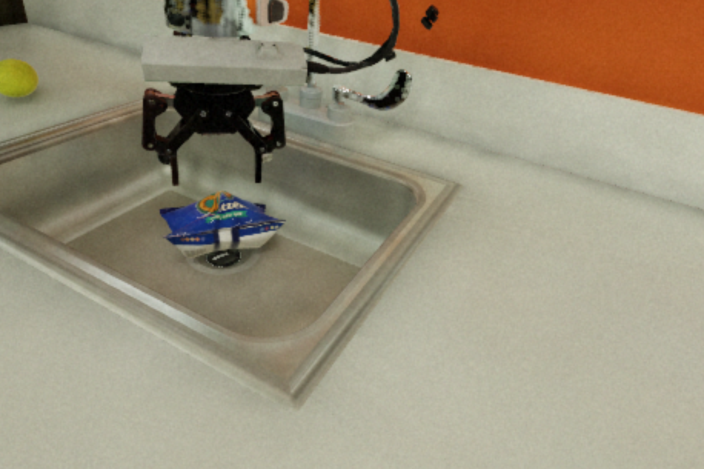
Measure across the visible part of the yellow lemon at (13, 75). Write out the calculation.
Actual size ~ 5.1 cm
Endpoints: (13, 58), (13, 96)
Size in pixels = 96 - 58 = 38 px
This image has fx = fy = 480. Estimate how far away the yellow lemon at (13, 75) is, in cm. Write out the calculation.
Depth = focal length * actual size / size in pixels = 480 * 5.1 / 38 = 64.4 cm
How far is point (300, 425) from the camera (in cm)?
28.9
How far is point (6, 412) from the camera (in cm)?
27.9
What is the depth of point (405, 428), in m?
0.293
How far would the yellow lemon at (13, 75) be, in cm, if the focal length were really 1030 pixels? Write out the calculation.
Depth = focal length * actual size / size in pixels = 1030 * 5.1 / 38 = 138.2 cm
